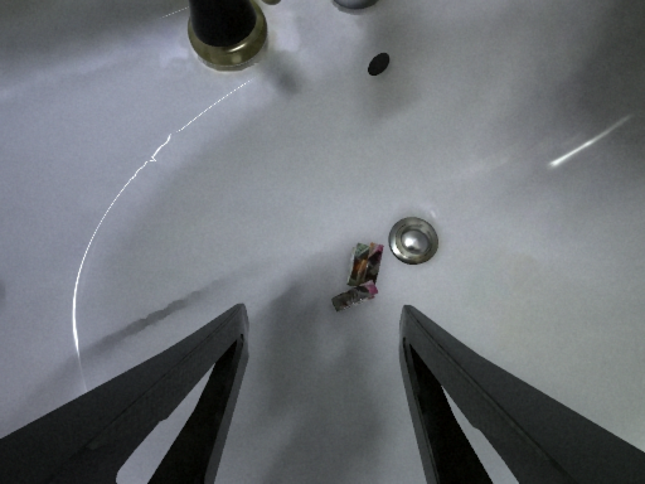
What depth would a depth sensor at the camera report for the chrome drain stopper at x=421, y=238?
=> 28.3 cm.
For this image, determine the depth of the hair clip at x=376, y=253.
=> 27.5 cm.
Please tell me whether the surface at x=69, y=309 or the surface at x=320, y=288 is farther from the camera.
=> The surface at x=320, y=288.
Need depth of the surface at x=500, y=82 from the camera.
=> 25.6 cm.
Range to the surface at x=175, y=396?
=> 5.3 cm.
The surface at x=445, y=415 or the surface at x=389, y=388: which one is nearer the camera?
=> The surface at x=445, y=415.
